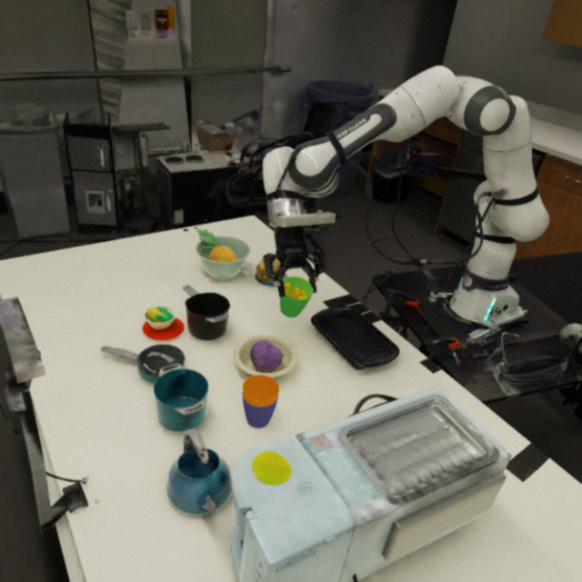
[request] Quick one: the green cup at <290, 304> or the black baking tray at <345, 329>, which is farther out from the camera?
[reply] the black baking tray
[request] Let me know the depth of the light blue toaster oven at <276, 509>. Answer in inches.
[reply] 27.4 inches
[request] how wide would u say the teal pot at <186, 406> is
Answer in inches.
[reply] 4.3 inches
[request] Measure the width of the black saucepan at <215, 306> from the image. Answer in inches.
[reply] 4.3 inches
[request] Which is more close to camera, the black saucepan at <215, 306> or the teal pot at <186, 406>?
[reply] the teal pot
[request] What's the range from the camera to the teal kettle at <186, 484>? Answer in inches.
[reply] 34.7 inches
